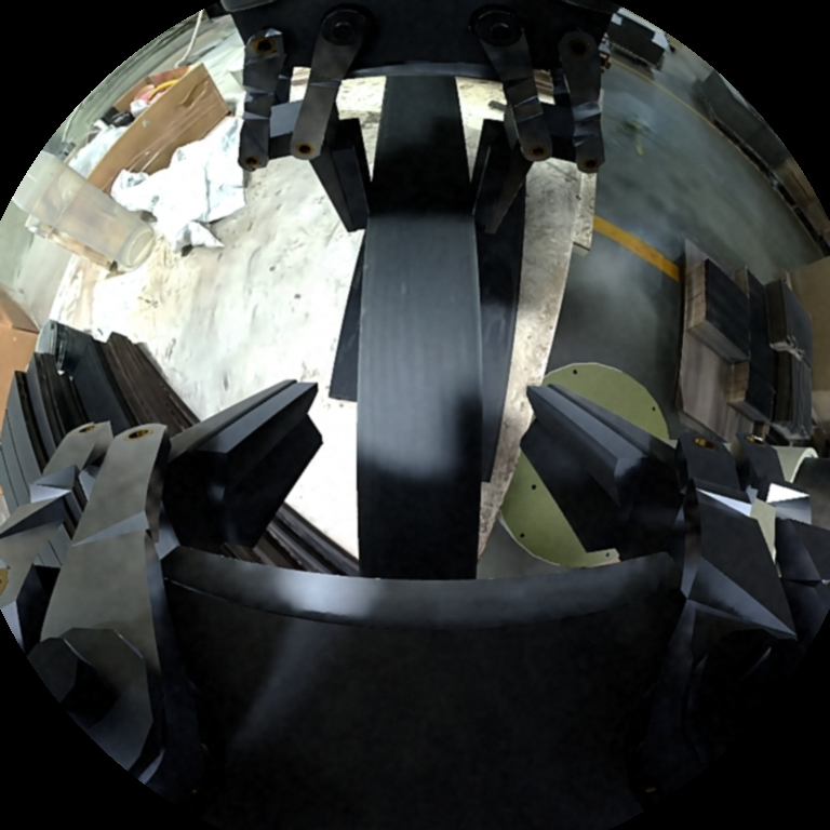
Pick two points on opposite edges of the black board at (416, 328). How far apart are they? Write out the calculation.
True span ≈ 4.8 cm
Edge pixels: (360, 328), (480, 328)
Span in the image = 480 - 360 = 120 px
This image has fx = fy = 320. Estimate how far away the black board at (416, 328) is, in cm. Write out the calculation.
Distance from the camera = focal length · true span / span in the image = 320 · 4.8 / 120 = 12.8 cm
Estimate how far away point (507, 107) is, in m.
0.07
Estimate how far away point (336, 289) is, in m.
0.28
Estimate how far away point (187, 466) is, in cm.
4.5
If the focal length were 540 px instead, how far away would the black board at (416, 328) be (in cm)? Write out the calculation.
Distance from the camera = focal length · true span / span in the image = 540 · 4.8 / 120 = 21.6 cm
